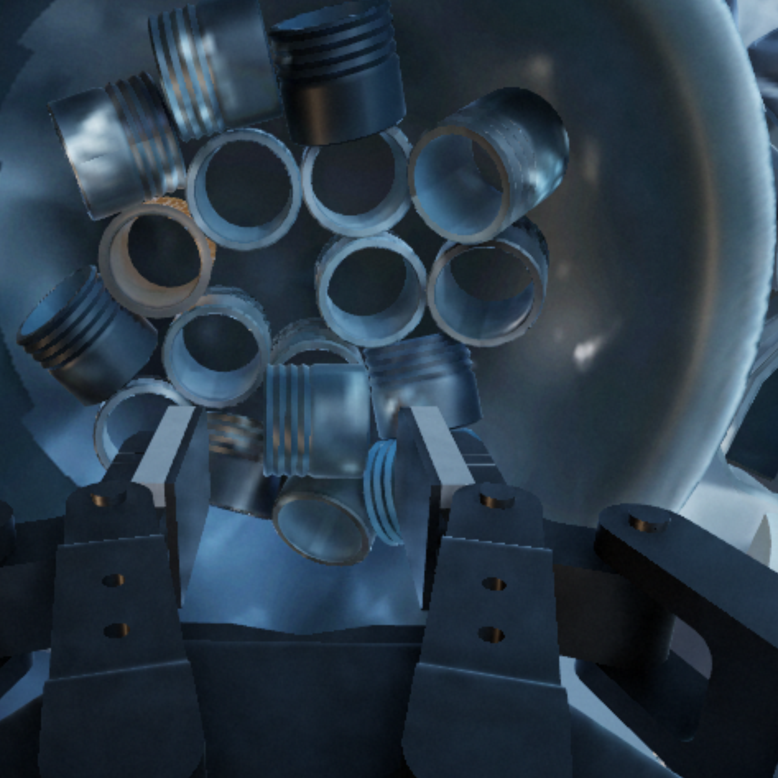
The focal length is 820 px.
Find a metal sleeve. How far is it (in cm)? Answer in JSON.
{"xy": [333, 403], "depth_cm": 19.1}
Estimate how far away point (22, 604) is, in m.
0.11
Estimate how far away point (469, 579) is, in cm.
8.5
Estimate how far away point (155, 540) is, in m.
0.09
